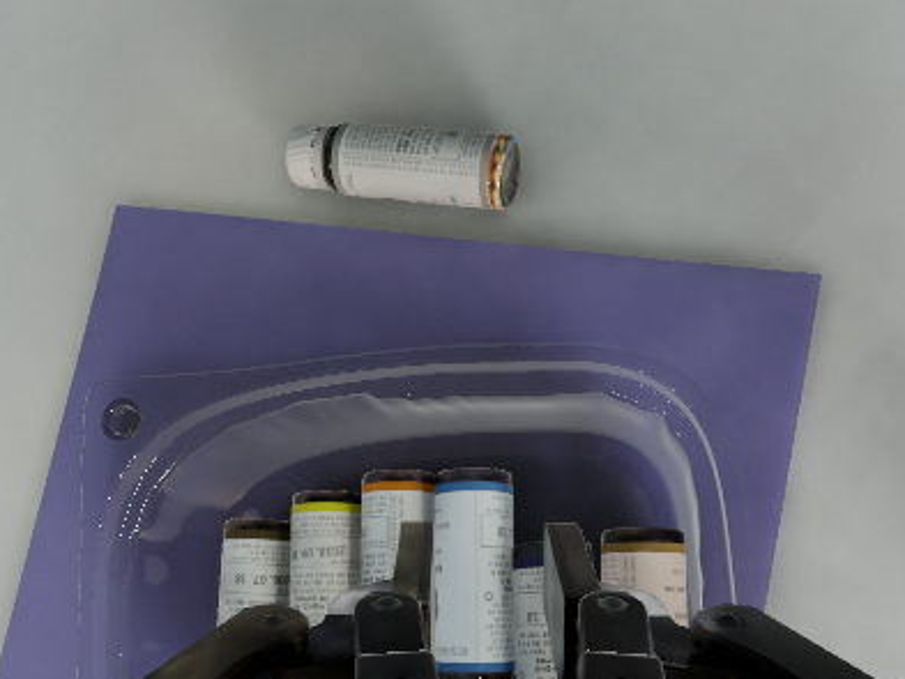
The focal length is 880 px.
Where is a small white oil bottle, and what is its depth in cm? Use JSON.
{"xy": [367, 171], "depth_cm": 29.3}
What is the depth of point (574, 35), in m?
0.303
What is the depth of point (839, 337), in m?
0.265
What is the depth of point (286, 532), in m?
0.281
